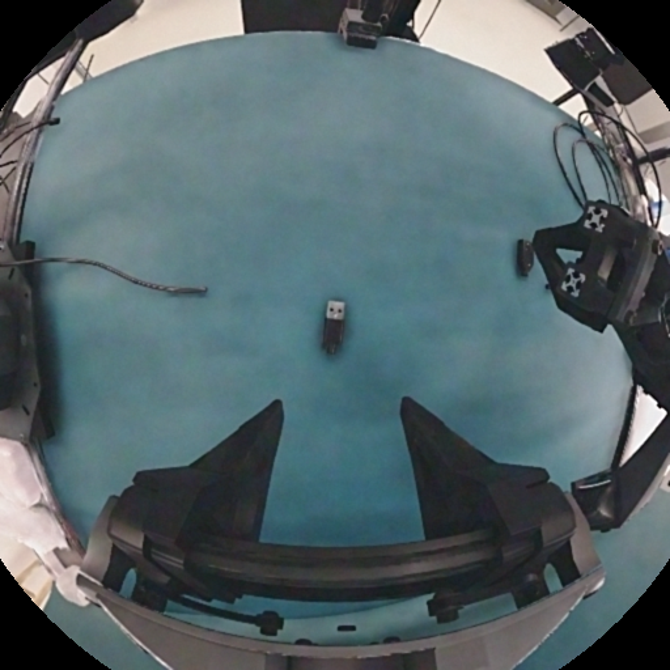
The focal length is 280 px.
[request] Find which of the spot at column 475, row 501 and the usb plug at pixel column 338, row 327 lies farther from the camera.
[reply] The usb plug at pixel column 338, row 327.
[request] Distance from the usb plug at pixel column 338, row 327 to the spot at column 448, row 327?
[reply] 0.093 meters.
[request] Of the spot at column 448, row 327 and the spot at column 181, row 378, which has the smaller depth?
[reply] The spot at column 181, row 378.
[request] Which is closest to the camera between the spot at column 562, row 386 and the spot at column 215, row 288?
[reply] The spot at column 215, row 288.
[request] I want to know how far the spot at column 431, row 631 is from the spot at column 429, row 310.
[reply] 0.412 meters.
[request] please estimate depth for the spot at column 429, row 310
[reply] 0.211 meters.
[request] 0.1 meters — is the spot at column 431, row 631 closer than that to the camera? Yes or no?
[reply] No.
